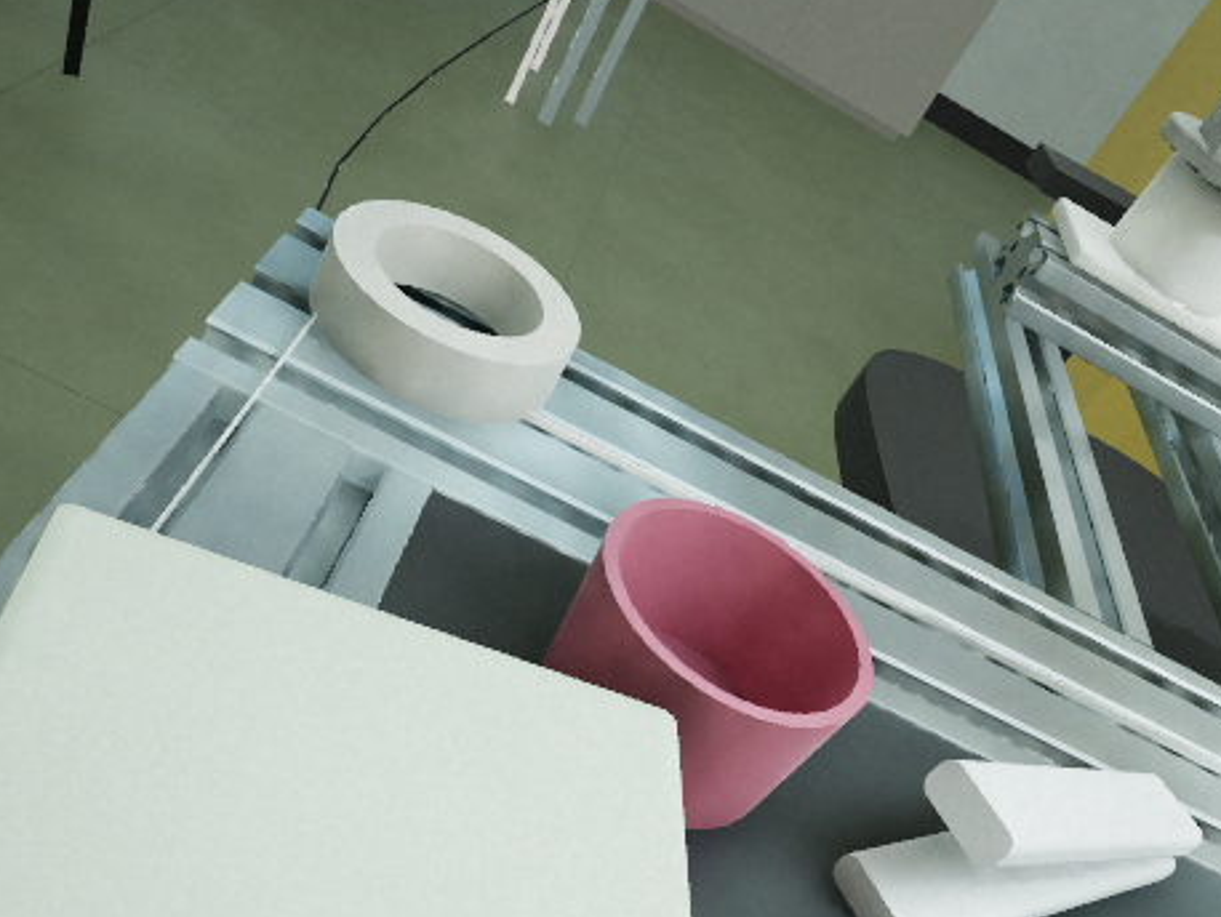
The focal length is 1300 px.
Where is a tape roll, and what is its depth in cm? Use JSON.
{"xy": [449, 363], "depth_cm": 29.3}
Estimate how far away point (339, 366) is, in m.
0.298
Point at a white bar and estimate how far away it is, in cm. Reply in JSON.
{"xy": [1025, 851], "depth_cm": 22.9}
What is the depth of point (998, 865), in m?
0.227
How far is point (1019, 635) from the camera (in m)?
0.361
